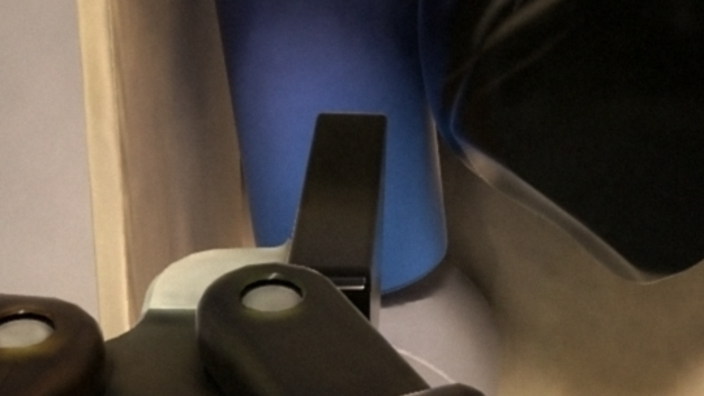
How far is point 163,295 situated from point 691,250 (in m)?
0.089

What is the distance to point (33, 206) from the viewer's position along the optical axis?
27.4 centimetres

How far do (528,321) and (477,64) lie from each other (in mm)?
78

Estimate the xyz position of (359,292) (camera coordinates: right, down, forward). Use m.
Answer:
(0.001, 0.008, 0.127)

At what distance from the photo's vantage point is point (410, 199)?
226 millimetres

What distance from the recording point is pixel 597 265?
25.1 cm

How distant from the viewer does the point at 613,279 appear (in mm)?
252

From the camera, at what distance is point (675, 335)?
25.4cm

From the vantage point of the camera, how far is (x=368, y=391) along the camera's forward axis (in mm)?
107

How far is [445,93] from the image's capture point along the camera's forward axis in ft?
0.657

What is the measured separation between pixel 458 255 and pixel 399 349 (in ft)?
0.142

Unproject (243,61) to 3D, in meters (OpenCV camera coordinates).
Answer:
(-0.015, -0.019, 0.219)

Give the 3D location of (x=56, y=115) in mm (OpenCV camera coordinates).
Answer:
(-50, -14, 265)

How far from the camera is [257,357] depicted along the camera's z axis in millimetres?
111

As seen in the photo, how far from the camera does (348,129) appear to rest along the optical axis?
0.509ft
